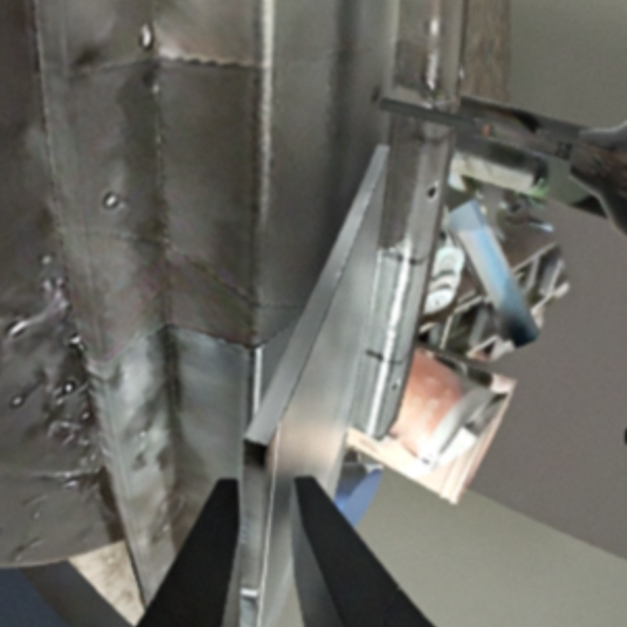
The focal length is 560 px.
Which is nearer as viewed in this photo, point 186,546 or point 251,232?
point 186,546

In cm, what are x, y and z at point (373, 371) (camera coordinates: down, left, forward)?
(2.6, -2.7, 24.6)

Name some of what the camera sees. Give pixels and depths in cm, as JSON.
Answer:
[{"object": "square grey metal plate", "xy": [288, 411], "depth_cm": 8.4}]

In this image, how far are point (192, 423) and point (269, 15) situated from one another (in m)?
0.144

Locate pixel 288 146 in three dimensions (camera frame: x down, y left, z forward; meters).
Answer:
(-0.041, 0.006, 0.133)

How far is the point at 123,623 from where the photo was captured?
0.459 metres

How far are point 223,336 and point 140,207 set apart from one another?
45mm

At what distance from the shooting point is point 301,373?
0.088m

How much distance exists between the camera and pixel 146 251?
0.156 metres

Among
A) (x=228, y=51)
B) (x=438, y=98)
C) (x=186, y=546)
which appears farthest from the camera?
(x=438, y=98)

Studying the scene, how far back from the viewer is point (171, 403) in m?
0.199

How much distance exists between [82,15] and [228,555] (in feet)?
0.373

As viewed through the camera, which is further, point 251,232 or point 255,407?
point 255,407

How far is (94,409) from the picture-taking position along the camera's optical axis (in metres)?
0.179

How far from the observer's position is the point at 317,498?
0.334ft

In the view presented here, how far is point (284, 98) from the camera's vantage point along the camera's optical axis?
0.124m

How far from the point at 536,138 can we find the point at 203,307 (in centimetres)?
10.5

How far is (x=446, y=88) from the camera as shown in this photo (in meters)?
0.167
